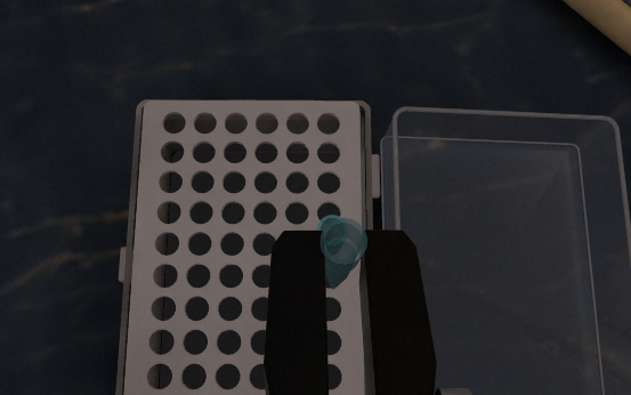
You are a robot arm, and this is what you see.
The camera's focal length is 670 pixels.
- does the camera sit more than 590 mm from the wooden stick near (601, 13)
Options: No | Yes
- No
- From where this photo was taken, how far away is point (265, 295)?
Options: 107 mm | 857 mm | 215 mm | 429 mm
- 215 mm
- Could you estimate how far point (456, 59) is from the camera?
Options: 143 mm | 300 mm | 68 mm | 32 mm
- 300 mm
